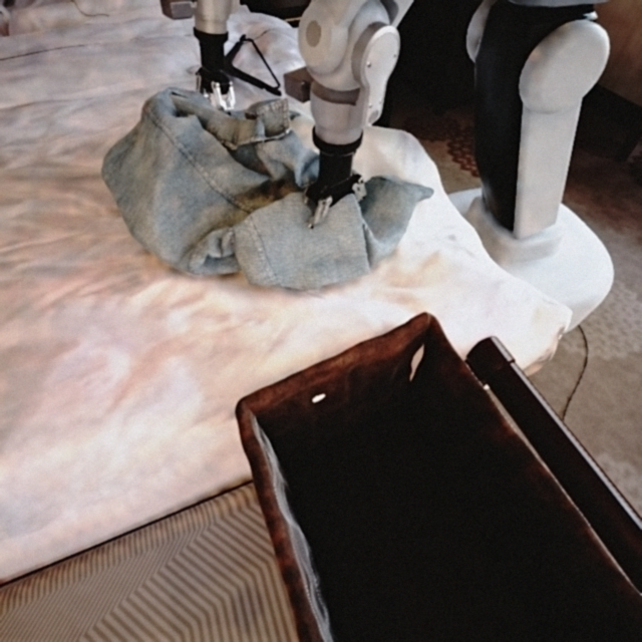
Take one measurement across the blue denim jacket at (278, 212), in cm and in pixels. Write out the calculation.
Physical span ≈ 48.3 cm
Opposite edges: (136, 123), (370, 270)
Span in pixels = √((370 - 136)² + (270 - 123)²) = 276 px
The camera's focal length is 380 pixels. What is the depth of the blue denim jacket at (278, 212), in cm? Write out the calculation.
Distance from the camera = focal length · physical span / span in pixels = 380 · 48.3 / 276 = 66.5 cm
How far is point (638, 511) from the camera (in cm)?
96.6
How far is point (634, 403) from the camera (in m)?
1.136
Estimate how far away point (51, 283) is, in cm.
62.1
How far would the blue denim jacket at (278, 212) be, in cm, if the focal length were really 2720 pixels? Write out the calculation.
Distance from the camera = focal length · physical span / span in pixels = 2720 · 48.3 / 276 = 476.0 cm
